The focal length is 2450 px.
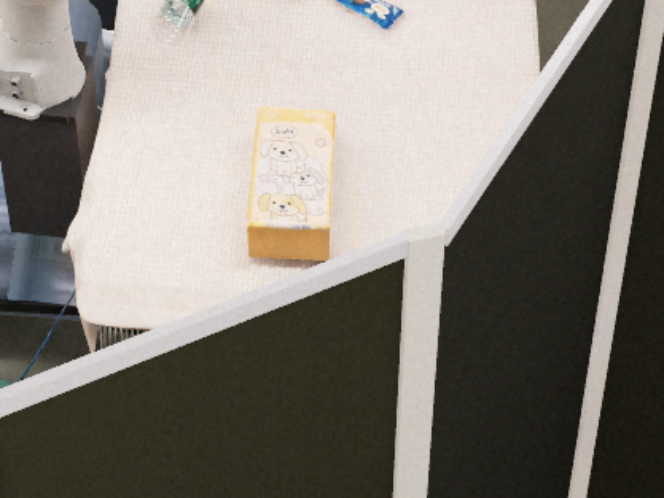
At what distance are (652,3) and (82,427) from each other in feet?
3.106

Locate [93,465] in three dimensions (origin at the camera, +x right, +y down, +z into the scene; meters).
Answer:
(-0.259, 0.235, 2.673)

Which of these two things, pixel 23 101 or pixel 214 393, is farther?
pixel 23 101

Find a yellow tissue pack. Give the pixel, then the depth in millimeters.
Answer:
(279, 143), 3924 millimeters

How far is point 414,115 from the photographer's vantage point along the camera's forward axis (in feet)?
13.399

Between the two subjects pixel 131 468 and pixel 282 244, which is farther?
pixel 282 244

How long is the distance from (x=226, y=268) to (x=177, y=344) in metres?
1.316

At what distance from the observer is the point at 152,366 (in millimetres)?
2586

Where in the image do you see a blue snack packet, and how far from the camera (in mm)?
(371, 3), 4214 mm

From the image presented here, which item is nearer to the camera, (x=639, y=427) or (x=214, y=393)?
(x=214, y=393)

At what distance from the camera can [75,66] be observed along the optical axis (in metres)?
4.072

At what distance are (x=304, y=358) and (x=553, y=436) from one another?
1028 mm

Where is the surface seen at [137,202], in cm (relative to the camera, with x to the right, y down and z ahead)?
(-31.3, -7.5, 396.5)

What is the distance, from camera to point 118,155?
402.5cm

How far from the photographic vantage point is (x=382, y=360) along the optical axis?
9.160 feet

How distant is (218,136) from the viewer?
4052 millimetres

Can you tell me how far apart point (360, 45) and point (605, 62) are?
121.8 cm

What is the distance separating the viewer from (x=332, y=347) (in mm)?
2721

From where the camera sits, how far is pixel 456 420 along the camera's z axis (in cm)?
304.9
